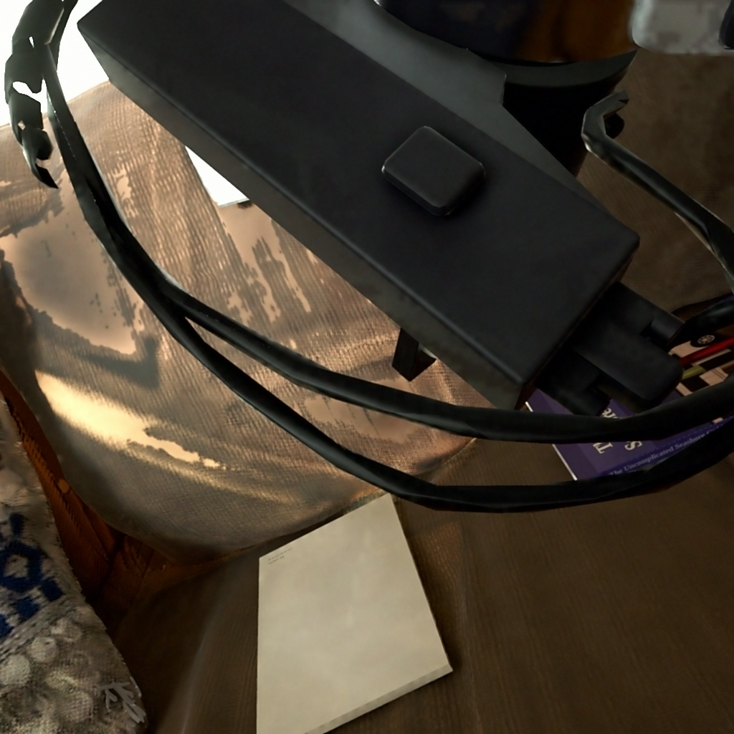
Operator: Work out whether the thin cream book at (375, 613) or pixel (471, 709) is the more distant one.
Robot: thin cream book at (375, 613)
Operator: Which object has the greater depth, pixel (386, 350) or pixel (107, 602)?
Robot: pixel (107, 602)
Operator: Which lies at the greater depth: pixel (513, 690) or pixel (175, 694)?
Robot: pixel (175, 694)
